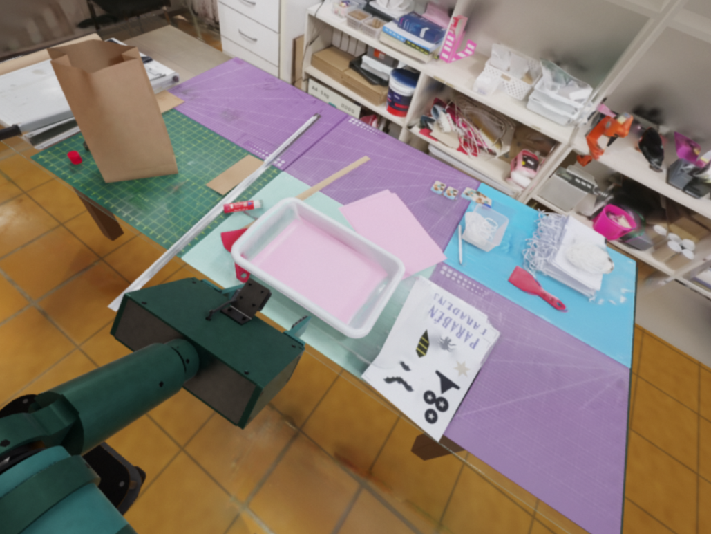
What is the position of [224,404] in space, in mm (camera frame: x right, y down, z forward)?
(-108, 112, 293)

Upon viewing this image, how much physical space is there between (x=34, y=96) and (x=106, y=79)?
0.60m

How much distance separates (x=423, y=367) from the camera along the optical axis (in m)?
0.90

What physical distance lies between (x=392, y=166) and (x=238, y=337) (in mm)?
1095

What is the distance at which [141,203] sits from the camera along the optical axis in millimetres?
1008

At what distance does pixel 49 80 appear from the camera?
1154 millimetres

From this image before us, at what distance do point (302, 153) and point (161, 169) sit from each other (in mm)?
461

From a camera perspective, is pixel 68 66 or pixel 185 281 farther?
pixel 68 66

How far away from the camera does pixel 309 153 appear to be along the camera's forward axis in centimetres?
125.0

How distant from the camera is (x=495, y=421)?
0.87 m

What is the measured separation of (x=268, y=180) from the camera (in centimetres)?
114.4

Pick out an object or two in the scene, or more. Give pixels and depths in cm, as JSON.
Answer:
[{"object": "white printed sheet", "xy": [432, 393], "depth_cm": 86.8}, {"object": "green cutting mat", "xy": [199, 145], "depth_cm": 117.3}, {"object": "blue mat", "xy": [612, 308], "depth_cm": 111.9}, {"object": "white paper guillotine", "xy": [37, 108], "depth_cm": 107.5}, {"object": "purple cutting mat", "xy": [256, 101], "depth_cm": 136.0}, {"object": "brown kraft paper bag", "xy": [110, 106], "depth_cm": 81.4}]

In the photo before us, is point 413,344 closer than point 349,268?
Yes

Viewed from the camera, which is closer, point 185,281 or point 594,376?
point 185,281

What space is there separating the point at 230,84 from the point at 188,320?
1.39 meters

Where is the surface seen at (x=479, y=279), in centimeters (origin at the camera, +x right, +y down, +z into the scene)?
(38.2, 3.4, 108.6)

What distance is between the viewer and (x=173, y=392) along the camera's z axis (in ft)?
0.87

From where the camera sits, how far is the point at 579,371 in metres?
0.98
